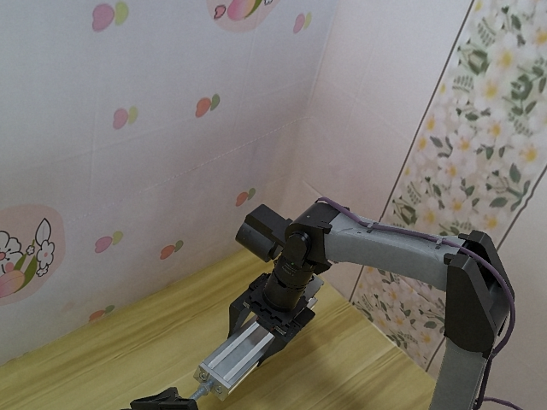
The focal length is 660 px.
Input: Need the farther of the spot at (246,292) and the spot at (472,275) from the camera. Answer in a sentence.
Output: The more distant is the spot at (246,292).
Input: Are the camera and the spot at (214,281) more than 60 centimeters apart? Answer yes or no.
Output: yes
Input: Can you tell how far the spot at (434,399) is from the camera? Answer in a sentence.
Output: That's 93.1 centimeters.
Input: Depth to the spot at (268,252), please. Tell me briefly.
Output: Close to 98.0 centimeters.
